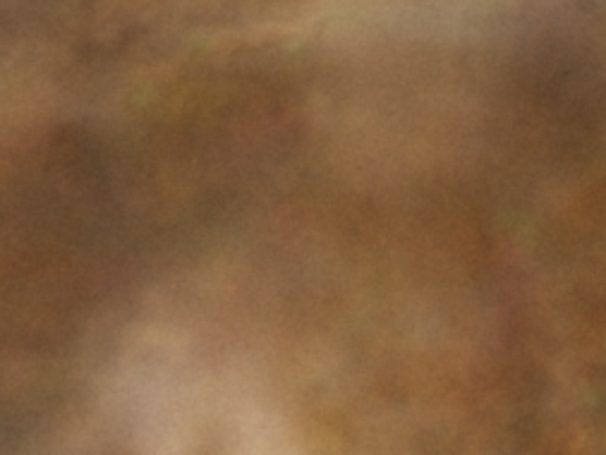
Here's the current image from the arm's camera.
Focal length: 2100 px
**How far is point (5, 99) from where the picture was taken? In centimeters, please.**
17.7 centimeters

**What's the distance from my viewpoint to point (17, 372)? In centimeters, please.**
19.6 centimeters

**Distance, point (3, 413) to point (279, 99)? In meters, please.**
0.040 meters

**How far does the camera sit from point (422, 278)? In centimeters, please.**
19.7 centimeters

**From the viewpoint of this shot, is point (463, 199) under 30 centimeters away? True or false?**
true

